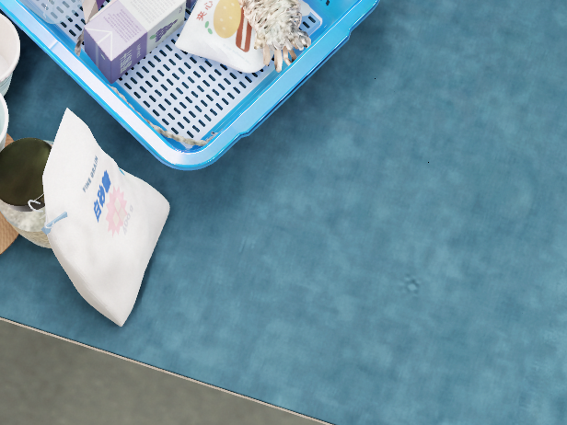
1. depth from camera for the white bag at [111, 202]
Options: 1.03 m | 2.97 m | 1.75 m
2.97 m
2. Could you estimate how far point [249, 394] is from the camera?
Options: 11.17 m | 5.81 m | 3.02 m
3.02 m
3. camera to point [399, 181] distance pls
Options: 3.08 m | 5.78 m
3.08 m
4. Is the separation between the blue basket at [244, 111] and the camera under 1.3 m?
Options: No | Yes
No
5. Estimate how far the blue basket at [244, 111] lies from the white bag at [111, 202] in the physical scene.
Options: 0.22 m | 0.14 m
0.14 m
6. is the camera less than 7 m away from point [514, 167]
Options: Yes | No
Yes
7. How far off is point [107, 52] from whoever took this picture?
Options: 1.51 m | 3.03 m
3.03 m
